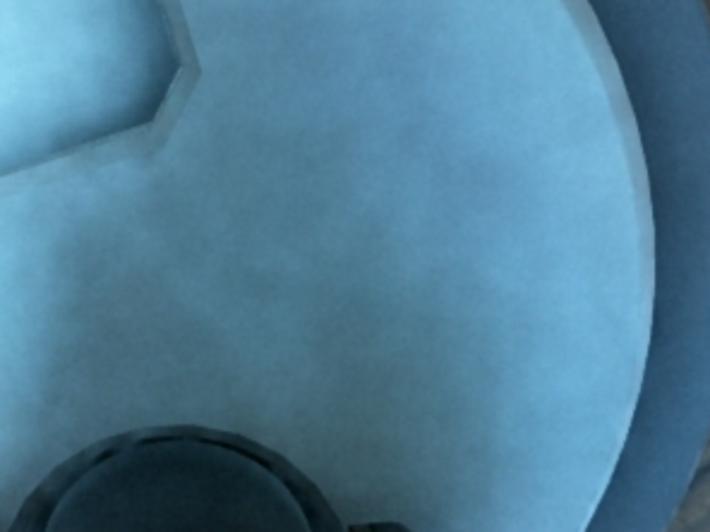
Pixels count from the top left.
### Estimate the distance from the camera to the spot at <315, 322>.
around 10.6 cm

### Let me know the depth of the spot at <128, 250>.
around 10.2 cm

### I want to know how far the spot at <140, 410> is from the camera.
around 10.5 cm

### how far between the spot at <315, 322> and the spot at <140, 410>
around 1.7 cm

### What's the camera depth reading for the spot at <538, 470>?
around 11.2 cm

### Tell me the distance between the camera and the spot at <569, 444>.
around 11.1 cm

